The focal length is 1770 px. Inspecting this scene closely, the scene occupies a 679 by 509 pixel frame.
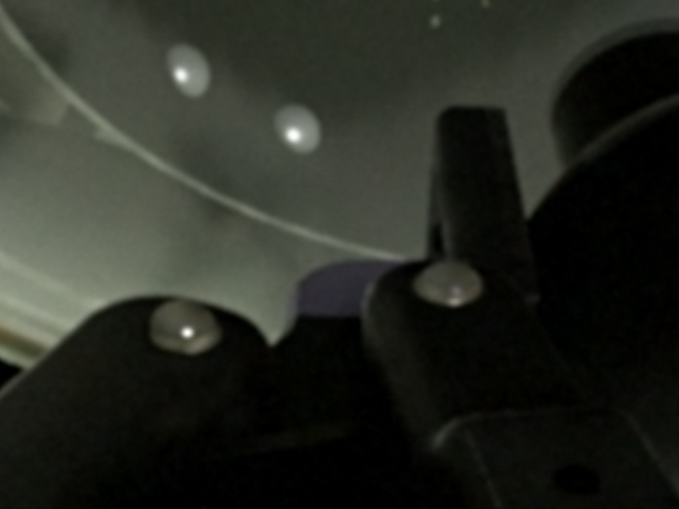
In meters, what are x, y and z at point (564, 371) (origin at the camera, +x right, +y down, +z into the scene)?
(0.015, 0.008, 0.117)

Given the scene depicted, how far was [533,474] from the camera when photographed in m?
0.099

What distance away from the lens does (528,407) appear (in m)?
0.113

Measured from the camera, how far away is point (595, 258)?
0.148 metres

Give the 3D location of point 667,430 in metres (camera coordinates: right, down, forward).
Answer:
(0.031, 0.017, 0.168)

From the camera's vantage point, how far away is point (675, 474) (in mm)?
176

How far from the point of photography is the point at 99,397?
11.4 centimetres

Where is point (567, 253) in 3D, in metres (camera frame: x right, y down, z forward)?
(0.019, 0.000, 0.148)

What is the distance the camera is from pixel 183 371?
0.117m

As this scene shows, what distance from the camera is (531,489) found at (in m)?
0.098

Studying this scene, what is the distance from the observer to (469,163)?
0.154m

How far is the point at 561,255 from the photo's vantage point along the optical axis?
14.9cm
